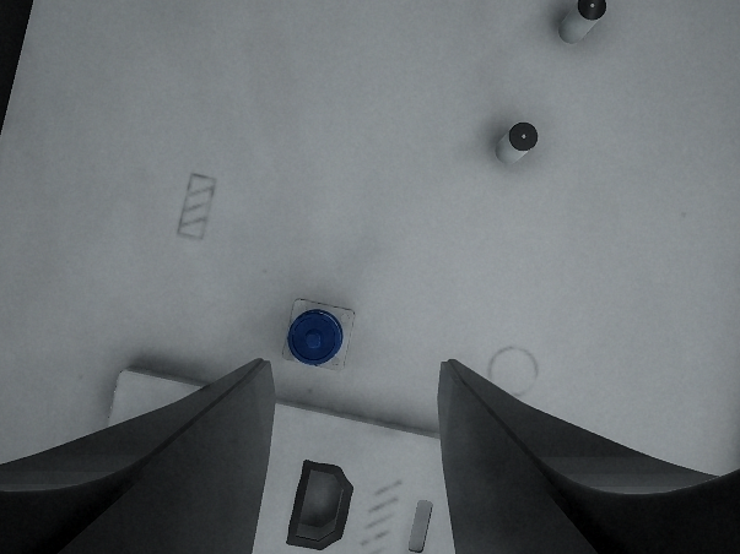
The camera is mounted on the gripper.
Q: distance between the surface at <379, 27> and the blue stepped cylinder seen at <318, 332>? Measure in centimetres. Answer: 9.3 centimetres
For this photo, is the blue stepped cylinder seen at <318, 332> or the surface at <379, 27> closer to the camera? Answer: The blue stepped cylinder seen at <318, 332>
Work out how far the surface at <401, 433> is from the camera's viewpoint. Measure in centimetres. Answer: 19.8 centimetres
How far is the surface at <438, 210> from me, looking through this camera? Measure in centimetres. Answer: 20.9 centimetres
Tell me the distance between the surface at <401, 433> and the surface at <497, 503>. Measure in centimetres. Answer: 12.0 centimetres
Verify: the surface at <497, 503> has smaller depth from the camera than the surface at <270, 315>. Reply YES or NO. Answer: YES
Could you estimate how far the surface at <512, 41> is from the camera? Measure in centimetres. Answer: 21.1 centimetres
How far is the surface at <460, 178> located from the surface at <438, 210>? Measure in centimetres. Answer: 1.1 centimetres
